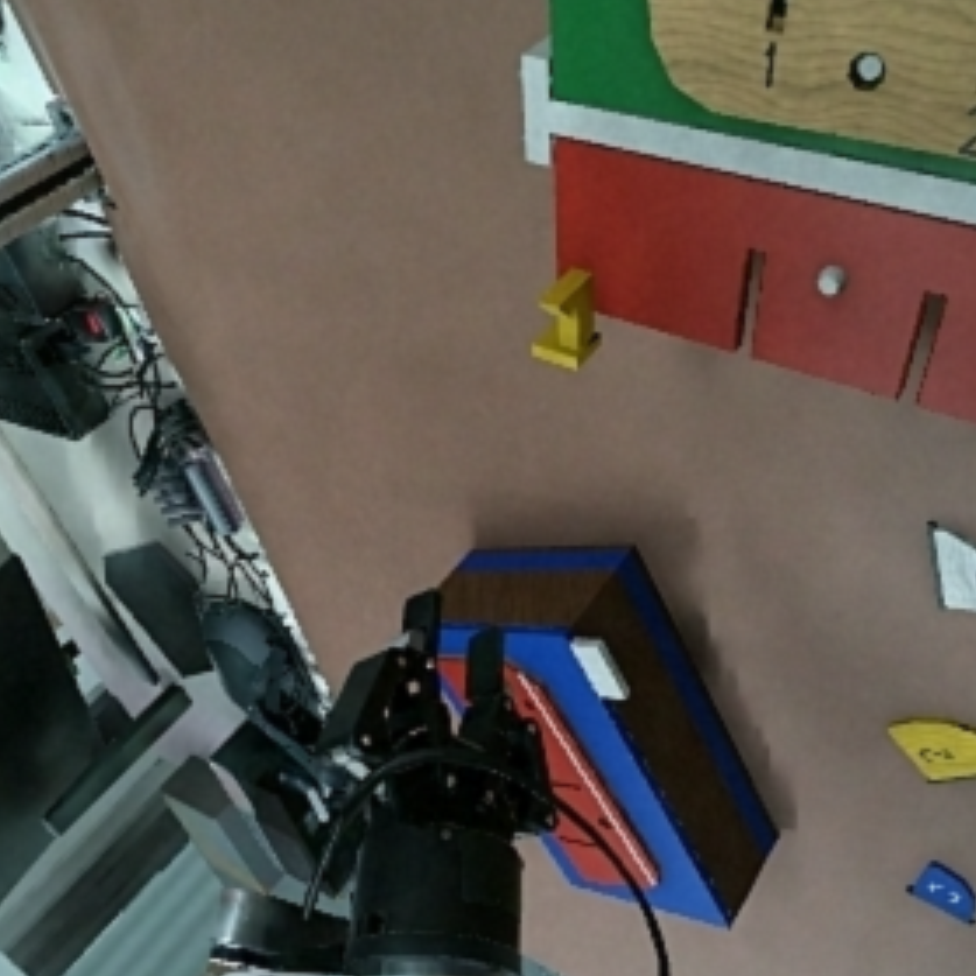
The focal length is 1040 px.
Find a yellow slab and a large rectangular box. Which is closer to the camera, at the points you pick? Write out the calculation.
Yellow slab: pixel (967, 743), depth ≈ 70.7 cm
Large rectangular box: pixel (694, 823), depth ≈ 83.0 cm
Comparison: 70.7 < 83.0
Closer: yellow slab
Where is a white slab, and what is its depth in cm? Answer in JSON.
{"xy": [967, 589], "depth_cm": 62.0}
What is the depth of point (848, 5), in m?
0.36
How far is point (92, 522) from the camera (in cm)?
139.2
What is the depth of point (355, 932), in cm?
43.8
